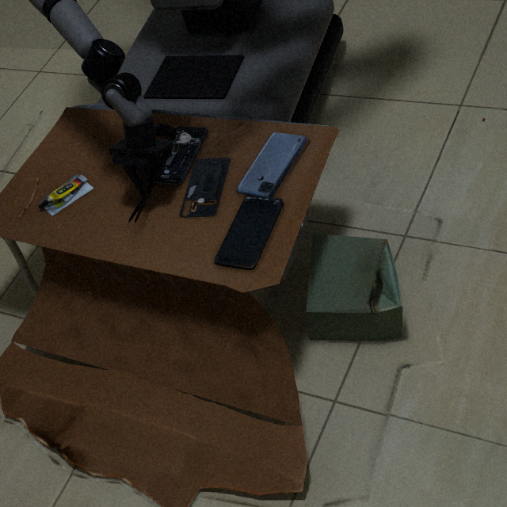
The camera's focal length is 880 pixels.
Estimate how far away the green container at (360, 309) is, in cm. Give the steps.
Actual size ≈ 19.7 cm
Opposite edges: (354, 340), (356, 236)
Size in pixels = √((356 − 354)² + (340 − 236)²) = 104 px
Distance = focal length × actual size / size in pixels = 880 × 19.7 / 104 = 166.7 cm
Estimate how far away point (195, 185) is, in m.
1.65
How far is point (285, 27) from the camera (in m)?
2.02
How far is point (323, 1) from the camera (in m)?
2.07
